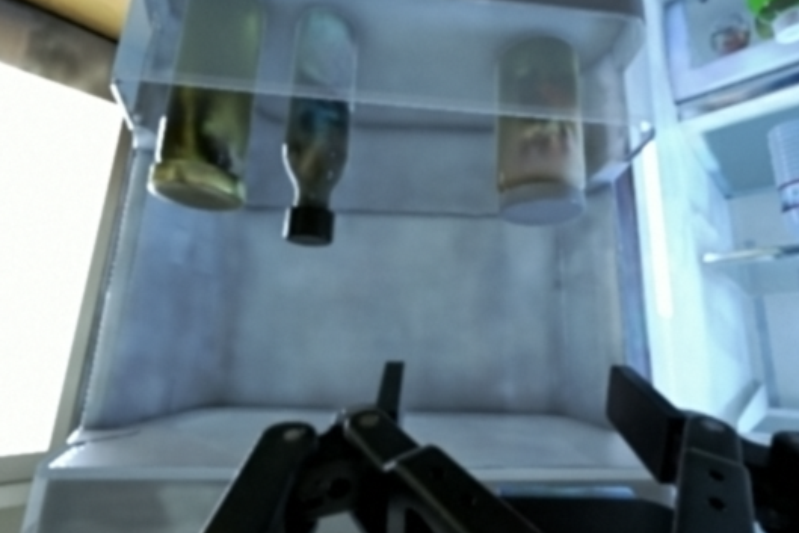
> Along the gripper's pointing direction, how far is the fingertip plane from the dark bottle near (311, 142)?
11.4 centimetres
> If I want the fingers aimed exactly at the dark bottle near (311, 142), how do I shift them without going forward?
10.1 centimetres to the left / 10.3 centimetres up
> how far ahead of the gripper tips is the spot at pixel (391, 218) along its axis
26.4 centimetres
> What vertical offset, in the gripper frame, lies between the spot at pixel (391, 218) and the gripper's approach axis?
4.4 centimetres up
> Gripper pointing at the spot at pixel (455, 308) with under 2 centimetres of offset from its axis?
No
> How far the fingers are from the spot at pixel (251, 299)?
30.3 centimetres
